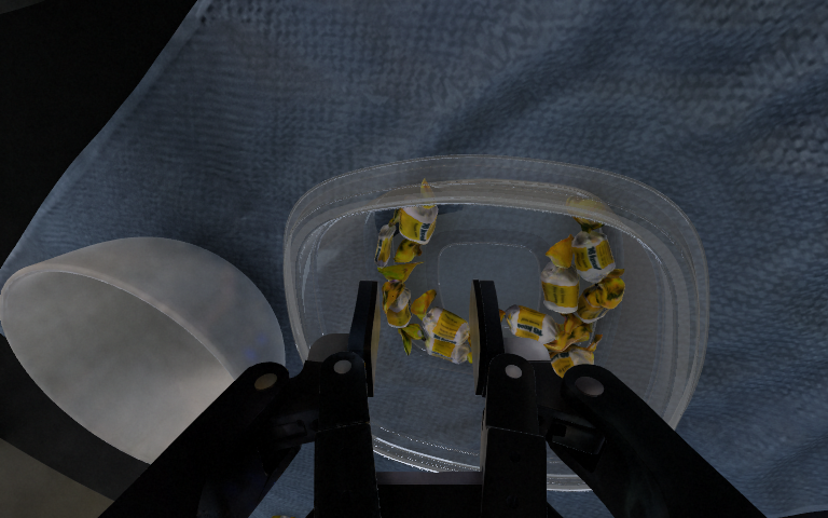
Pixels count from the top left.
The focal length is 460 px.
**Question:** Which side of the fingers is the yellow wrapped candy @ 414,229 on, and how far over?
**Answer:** Left 0.3 centimeters.

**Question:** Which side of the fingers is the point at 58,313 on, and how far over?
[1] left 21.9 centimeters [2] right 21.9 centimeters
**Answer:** 1

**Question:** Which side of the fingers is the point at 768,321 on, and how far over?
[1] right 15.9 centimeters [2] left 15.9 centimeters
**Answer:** 1

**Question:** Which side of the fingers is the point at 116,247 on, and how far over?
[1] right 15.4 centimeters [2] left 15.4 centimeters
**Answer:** 2

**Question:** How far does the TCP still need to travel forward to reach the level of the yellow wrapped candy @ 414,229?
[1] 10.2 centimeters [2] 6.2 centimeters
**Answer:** 2

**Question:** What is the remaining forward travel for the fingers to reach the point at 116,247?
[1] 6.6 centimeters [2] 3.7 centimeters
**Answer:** 1

